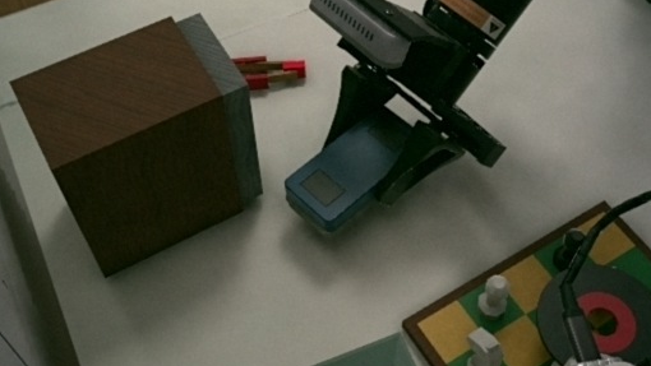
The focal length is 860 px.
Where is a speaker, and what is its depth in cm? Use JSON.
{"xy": [128, 151], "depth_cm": 56.8}
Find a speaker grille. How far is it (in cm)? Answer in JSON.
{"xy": [240, 102], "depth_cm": 59.7}
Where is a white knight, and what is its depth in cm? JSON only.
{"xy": [478, 341], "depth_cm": 57.9}
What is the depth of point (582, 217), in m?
0.682
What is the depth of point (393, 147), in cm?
67.1
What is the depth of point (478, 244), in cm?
68.2
